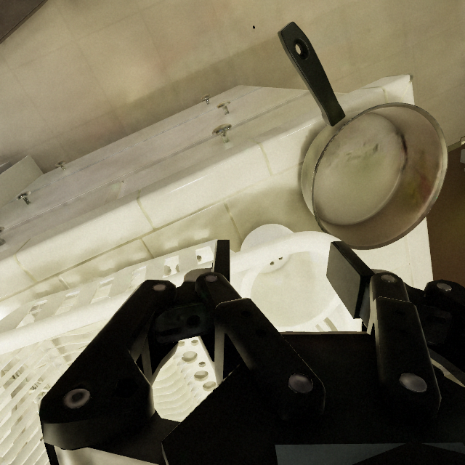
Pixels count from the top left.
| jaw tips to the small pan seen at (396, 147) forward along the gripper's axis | 25.6 cm |
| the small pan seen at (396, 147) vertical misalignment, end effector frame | up by 2.2 cm |
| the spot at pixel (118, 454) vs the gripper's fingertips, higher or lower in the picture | lower |
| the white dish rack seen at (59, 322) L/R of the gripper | left |
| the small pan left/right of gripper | right |
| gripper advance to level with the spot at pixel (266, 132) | 27.6 cm |
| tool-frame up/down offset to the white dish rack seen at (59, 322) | down by 10.8 cm |
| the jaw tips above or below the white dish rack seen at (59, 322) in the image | above |
